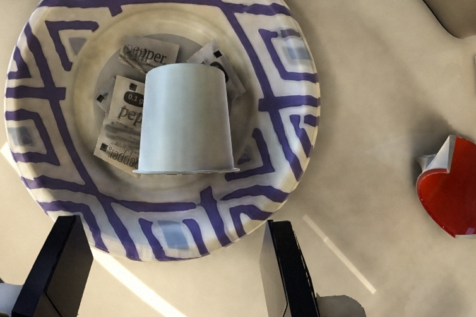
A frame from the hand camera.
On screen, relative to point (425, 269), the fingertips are higher.
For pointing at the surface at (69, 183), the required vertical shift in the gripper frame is down.
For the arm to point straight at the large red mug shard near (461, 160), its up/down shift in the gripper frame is 2.0 cm down.
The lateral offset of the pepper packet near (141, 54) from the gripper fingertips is 2.5 cm to the left.
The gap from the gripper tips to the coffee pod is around 4.6 cm.
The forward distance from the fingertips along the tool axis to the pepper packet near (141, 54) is 9.0 cm.
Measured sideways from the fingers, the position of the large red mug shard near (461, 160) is 20.6 cm to the right.
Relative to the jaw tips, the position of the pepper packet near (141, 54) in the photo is higher.
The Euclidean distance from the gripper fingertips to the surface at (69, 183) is 7.3 cm.
